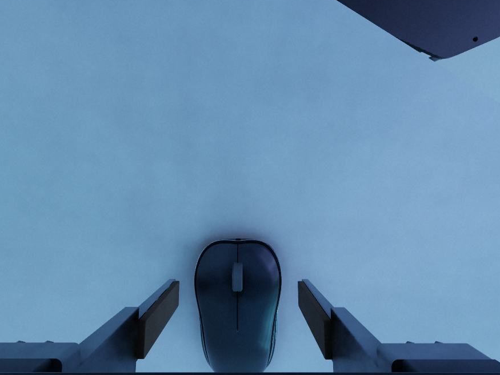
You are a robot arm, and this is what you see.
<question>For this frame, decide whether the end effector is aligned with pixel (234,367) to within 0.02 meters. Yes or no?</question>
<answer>No</answer>
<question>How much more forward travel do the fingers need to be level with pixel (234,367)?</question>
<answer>0.5 centimeters</answer>
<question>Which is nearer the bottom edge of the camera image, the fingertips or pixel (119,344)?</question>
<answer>Pixel (119,344)</answer>
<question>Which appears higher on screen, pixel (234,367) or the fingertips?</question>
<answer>The fingertips</answer>
